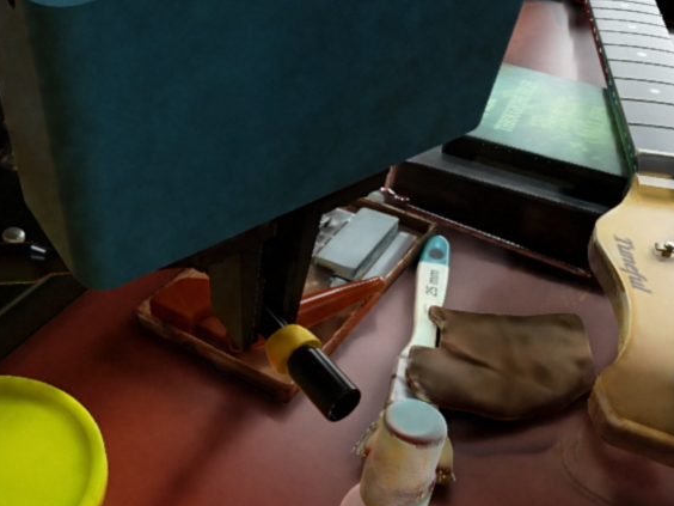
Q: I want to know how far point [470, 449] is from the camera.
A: 360 millimeters
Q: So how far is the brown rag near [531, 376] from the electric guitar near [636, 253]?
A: 72 millimeters
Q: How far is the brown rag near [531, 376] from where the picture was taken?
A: 390 millimeters
